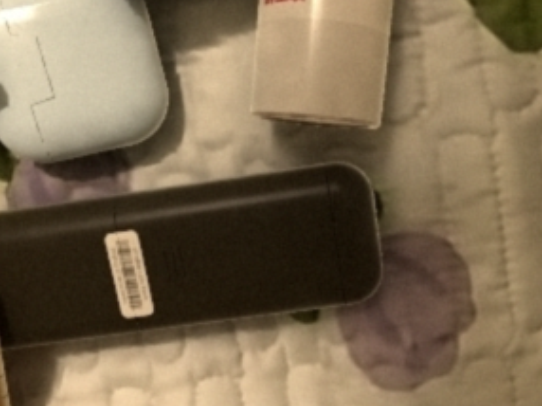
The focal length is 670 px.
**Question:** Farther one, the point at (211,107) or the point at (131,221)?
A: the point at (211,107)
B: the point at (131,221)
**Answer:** A: the point at (211,107)

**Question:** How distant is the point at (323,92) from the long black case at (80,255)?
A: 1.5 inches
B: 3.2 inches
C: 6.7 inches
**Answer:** B: 3.2 inches

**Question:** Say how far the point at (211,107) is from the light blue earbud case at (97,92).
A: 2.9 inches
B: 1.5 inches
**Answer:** B: 1.5 inches

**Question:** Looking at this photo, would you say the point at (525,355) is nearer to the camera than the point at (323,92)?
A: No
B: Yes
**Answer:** A: No

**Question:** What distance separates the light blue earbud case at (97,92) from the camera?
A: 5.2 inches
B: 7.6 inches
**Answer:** B: 7.6 inches

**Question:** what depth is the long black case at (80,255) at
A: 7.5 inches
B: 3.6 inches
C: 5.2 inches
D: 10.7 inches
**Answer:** A: 7.5 inches

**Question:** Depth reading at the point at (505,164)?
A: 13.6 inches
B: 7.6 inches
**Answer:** B: 7.6 inches

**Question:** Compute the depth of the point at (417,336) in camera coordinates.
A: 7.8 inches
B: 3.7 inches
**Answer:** A: 7.8 inches

